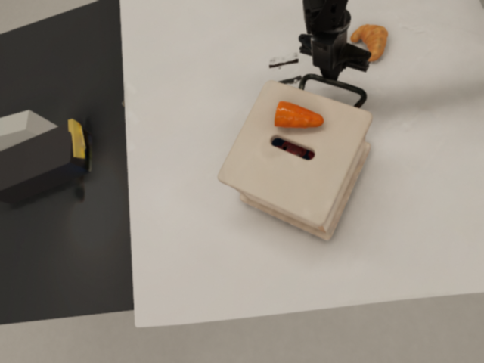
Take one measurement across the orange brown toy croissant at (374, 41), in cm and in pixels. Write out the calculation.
Real size ≈ 5.8 cm
Edge pixels: (360, 25), (383, 52)
Size in pixels = √((383 - 360)² + (52 - 25)²) = 35 px
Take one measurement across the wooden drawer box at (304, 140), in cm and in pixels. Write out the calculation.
Real size ≈ 21.8 cm
Edge pixels: (270, 214), (333, 79)
Size in pixels = √((333 - 270)² + (214 - 79)²) = 149 px
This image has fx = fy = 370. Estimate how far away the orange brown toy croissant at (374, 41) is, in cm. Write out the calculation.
Depth = focal length · real size / size in pixels = 370 · 5.8 / 35 = 61.3 cm
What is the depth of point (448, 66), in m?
0.547
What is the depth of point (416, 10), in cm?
58.7
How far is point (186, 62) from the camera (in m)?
0.688
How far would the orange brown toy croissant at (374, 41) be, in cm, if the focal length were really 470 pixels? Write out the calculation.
Depth = focal length · real size / size in pixels = 470 · 5.8 / 35 = 77.9 cm
